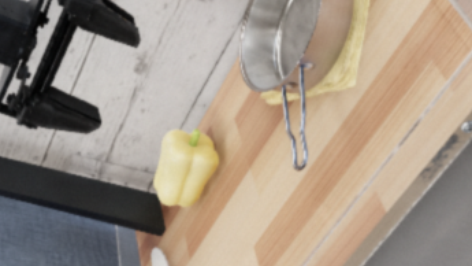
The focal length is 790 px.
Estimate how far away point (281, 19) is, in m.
0.57
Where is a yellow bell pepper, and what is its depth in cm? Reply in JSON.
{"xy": [197, 151], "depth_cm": 63.0}
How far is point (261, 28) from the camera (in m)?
0.57
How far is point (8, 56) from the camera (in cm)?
46.5
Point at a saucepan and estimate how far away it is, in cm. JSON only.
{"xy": [307, 34], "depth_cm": 53.6}
